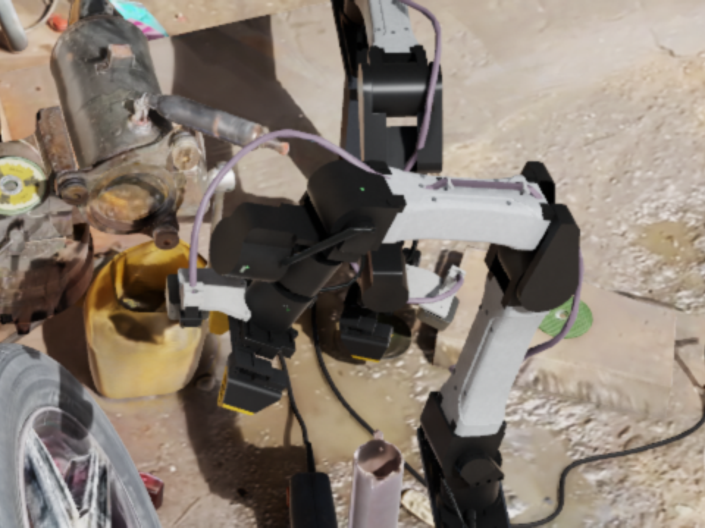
The distance separating the yellow grinding disc @ (x=34, y=195) and the light brown block @ (x=641, y=352) is roughly 92 cm.
The yellow grinding disc @ (x=34, y=195) is at a depth of 388 cm.
The light brown block @ (x=641, y=352) sits 445 cm from the camera.
In camera coordinates, the surface at (x=492, y=222) has a depth of 353 cm.
As far as I can tell, the dark metal cylinder @ (x=122, y=121) is 385 cm from the camera.
The surface at (x=442, y=490) appears at a camera distance of 386 cm.
Along the camera's viewing axis, the surface at (x=103, y=33) is 394 cm out.
Between the surface at (x=544, y=361) and the surface at (x=363, y=244), the greater distance from the camera belongs to the surface at (x=544, y=361).
